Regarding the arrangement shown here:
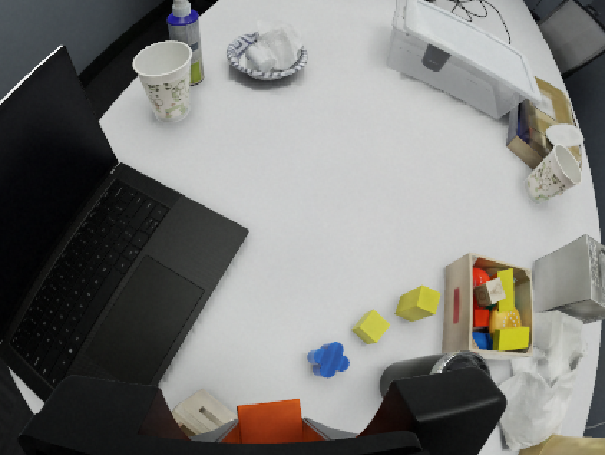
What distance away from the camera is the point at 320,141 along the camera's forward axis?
50.2 cm

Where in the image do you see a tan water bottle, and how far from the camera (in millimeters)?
(558, 449), 279 millimeters

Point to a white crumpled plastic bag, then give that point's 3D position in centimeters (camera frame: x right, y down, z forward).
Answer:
[544,408], at (36.3, 25.5, 32.2)

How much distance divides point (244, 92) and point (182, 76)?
0.143 m

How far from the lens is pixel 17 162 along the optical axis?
229 millimetres

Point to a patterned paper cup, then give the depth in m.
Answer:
(172, 91), 0.407 m

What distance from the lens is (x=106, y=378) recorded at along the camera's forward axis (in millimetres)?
297

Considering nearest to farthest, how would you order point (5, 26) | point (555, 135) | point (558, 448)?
point (558, 448) < point (555, 135) < point (5, 26)

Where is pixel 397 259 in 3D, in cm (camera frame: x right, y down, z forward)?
(13.6, 4.4, 44.0)

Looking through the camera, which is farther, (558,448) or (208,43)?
(208,43)

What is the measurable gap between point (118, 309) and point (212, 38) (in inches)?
22.34

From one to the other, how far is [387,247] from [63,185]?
1.461 ft

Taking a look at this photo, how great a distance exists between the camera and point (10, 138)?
20.7 centimetres

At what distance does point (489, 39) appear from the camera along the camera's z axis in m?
0.580

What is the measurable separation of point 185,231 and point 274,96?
0.292 metres

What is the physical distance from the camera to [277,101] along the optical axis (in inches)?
20.66

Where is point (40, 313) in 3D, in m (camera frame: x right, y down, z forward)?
(-0.338, 0.112, 0.306)

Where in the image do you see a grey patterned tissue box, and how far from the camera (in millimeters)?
(577, 279), 366 millimeters

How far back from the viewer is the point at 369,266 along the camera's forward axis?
429 mm

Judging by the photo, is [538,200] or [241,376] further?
[538,200]

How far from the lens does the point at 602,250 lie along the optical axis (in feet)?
1.195
